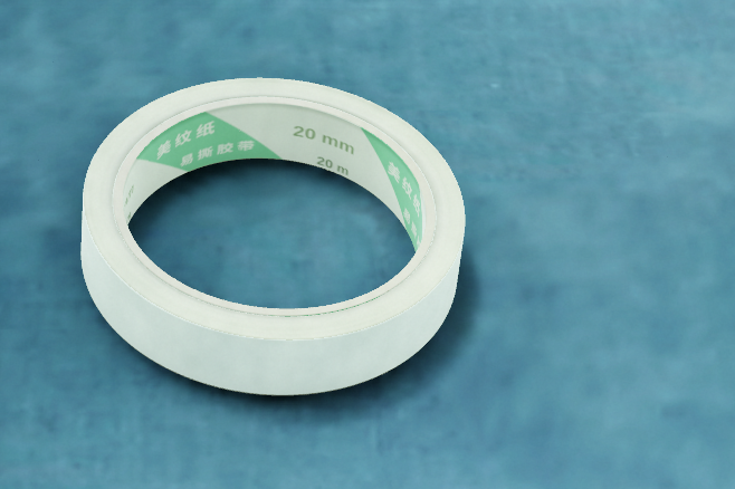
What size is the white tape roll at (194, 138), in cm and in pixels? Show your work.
True size ≈ 9.6 cm
Edges: (81, 236), (463, 236)
Apparent size = 463 - 81 = 382 px
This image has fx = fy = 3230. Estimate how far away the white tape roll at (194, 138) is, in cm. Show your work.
Depth = focal length · true size / apparent size = 3230 · 9.6 / 382 = 81.2 cm
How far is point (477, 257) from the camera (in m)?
0.844
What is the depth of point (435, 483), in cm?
78.5
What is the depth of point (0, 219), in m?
0.837
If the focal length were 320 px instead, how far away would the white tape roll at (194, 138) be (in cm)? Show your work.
Depth = focal length · true size / apparent size = 320 · 9.6 / 382 = 8.0 cm
